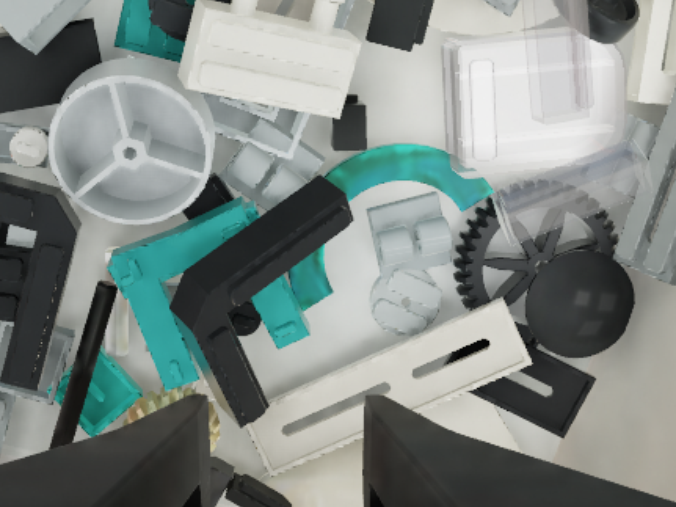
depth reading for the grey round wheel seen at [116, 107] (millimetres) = 229
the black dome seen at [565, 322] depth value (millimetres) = 263
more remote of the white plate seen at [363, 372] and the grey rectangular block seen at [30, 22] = white plate
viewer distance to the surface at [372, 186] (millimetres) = 258
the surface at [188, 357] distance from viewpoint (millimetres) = 253
